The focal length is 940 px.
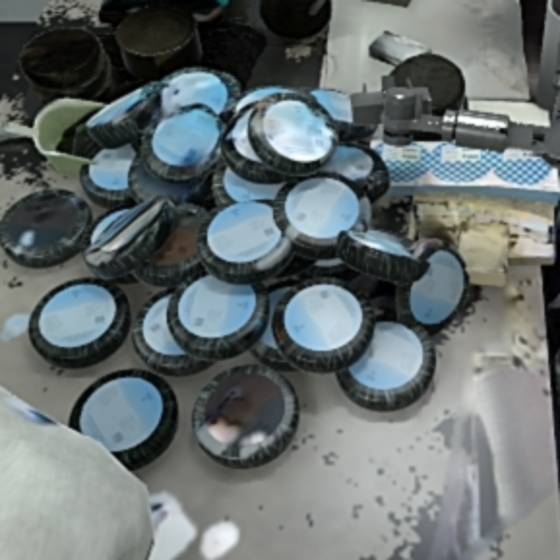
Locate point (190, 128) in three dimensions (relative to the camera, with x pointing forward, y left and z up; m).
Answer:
(2.086, 0.196, 0.333)

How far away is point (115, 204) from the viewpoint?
2181 millimetres

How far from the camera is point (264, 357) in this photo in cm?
187.9

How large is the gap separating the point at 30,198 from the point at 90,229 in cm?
18.1

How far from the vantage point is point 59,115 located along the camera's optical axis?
233.8 cm

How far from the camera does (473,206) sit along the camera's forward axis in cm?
205.9

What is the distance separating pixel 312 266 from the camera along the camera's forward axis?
1.99 meters

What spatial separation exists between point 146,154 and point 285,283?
0.44 m

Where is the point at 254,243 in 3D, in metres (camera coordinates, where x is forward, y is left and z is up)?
(1.879, 0.049, 0.073)

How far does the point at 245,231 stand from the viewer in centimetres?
189.8

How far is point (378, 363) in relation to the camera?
5.995 ft

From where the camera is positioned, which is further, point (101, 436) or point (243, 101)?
point (243, 101)

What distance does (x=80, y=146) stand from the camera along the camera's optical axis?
2292 millimetres

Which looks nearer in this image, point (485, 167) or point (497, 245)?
point (497, 245)

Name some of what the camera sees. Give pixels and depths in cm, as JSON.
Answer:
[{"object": "dark tea cake", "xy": [297, 24], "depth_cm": 243.4}, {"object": "cream block", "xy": [485, 239], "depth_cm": 194.7}, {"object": "wrapped tea cake", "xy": [192, 130], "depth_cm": 208.2}]

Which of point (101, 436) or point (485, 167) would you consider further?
point (485, 167)

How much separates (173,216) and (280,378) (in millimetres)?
407

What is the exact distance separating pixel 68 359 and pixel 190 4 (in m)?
1.05
